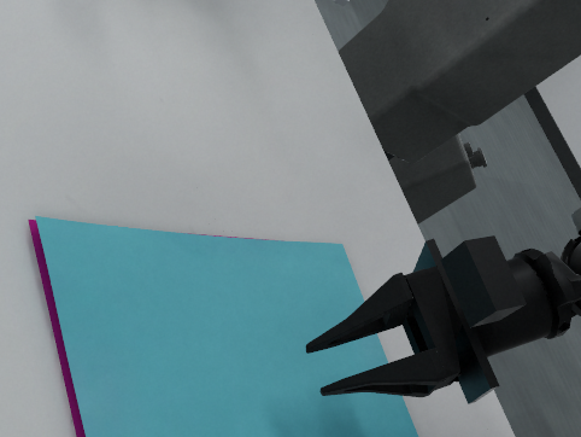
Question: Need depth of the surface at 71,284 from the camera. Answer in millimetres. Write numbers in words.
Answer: Four hundred eight millimetres.

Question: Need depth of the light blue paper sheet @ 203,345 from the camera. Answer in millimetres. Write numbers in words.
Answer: Four hundred sixty-one millimetres.

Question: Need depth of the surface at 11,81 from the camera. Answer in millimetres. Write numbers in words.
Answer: Four hundred seventy-three millimetres.

